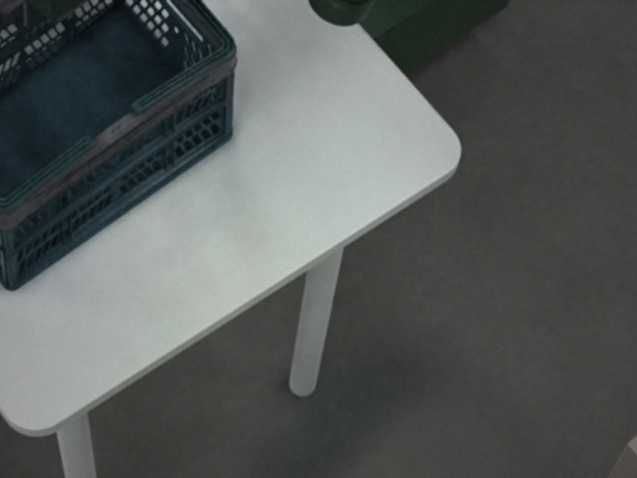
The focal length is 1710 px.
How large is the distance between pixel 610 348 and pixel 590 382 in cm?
6.7

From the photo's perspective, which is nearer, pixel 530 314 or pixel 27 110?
pixel 27 110

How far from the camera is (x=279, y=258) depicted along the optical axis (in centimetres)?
181.6

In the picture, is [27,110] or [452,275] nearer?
[27,110]

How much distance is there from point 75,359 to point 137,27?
0.40 metres

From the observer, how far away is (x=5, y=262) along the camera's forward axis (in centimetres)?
173.8

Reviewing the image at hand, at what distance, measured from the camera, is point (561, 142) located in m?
2.79

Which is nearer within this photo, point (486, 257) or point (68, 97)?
point (68, 97)

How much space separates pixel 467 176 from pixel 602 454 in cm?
50.0

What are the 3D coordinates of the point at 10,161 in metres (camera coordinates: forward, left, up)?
(1.838, 0.330, 0.083)

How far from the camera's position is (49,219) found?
1740 millimetres

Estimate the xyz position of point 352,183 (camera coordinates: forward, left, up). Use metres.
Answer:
(1.861, -0.037, 0.060)

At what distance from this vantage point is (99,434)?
2521mm

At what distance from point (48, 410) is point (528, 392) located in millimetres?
1058

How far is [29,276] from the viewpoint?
1.78 metres

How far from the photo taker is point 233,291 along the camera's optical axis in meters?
1.79

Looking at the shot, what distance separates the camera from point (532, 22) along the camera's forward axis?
2.89 m
